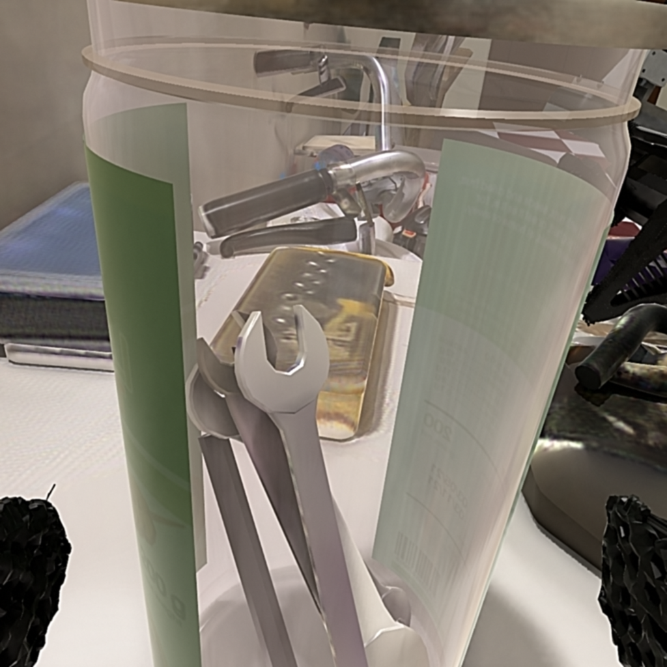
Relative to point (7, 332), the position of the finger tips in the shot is lower.
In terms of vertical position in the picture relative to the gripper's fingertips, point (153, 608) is further down.
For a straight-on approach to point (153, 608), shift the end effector 3.7 cm to the left and 3.0 cm down.
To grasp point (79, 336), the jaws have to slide left.
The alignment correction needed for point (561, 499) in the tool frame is 8.8 cm to the right and 7.9 cm down.
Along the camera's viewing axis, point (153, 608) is 11.9 cm out.
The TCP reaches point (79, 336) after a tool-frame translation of 13.0 cm to the left, 5.7 cm down and 19.7 cm forward.
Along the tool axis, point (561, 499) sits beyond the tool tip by 9.7 cm.
